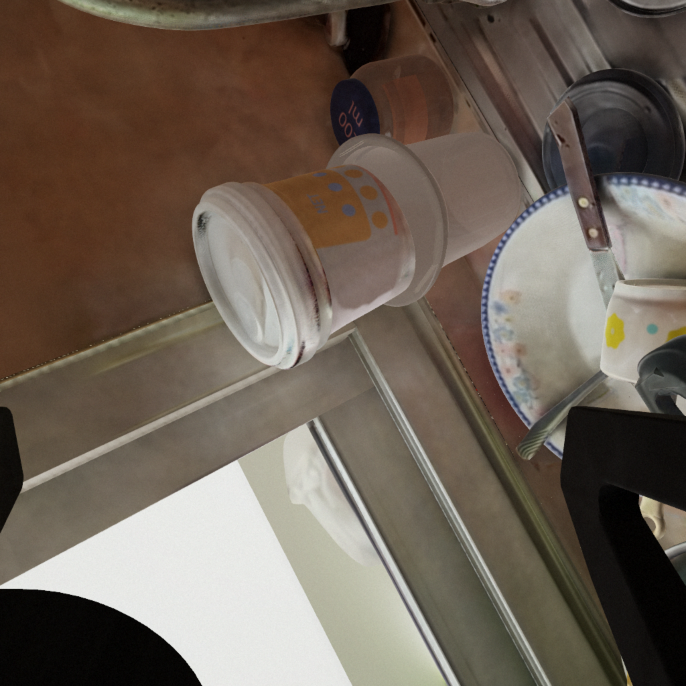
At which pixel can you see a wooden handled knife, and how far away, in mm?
(598, 237), 391 mm

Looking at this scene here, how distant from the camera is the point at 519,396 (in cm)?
49.3

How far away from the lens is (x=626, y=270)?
43.3cm

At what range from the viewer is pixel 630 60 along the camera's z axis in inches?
15.56

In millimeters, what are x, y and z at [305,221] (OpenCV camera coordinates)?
(-22, -72, 369)

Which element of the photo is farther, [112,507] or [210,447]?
[210,447]

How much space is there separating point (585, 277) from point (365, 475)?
0.815 ft

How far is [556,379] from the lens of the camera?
0.49m

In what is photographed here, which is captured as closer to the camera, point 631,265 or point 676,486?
point 676,486

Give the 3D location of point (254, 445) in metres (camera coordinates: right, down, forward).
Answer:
(-0.074, 0.086, 0.522)

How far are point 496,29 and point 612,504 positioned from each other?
0.47m

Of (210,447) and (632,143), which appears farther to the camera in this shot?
(210,447)

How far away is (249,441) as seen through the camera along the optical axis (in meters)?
0.52

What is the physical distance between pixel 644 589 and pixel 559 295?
0.42 meters

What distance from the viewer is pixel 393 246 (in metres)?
0.40

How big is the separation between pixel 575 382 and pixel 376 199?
0.22m

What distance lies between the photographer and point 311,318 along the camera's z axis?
36.6 centimetres

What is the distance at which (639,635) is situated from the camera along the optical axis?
7.7 cm
